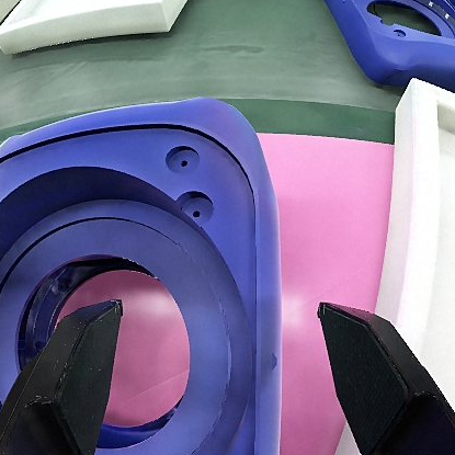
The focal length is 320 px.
Compute the x-y correction (gripper frame, no approach) needed to point the gripper at the blue housing at pixel x=388, y=64. A rough figure will do. Reply in plain English.
16 cm to the right and 12 cm up, then it's aligned.
Compute the x-y correction (gripper frame, no approach) needed to point the gripper at the spot at pixel x=399, y=58. A rough figure will do. Reply in plain English.
17 cm to the right and 13 cm up, then it's aligned.
Compute the x-y correction (gripper frame, no approach) needed to point the gripper at the spot at pixel x=7, y=343. A rough figure will do. Reply in plain English.
11 cm to the left and 4 cm down, then it's aligned.
Compute the x-y correction (gripper frame, no approach) needed to point the gripper at the spot at pixel x=179, y=110. A rough figure will do. Reply in plain English.
2 cm to the left and 6 cm up, then it's aligned.
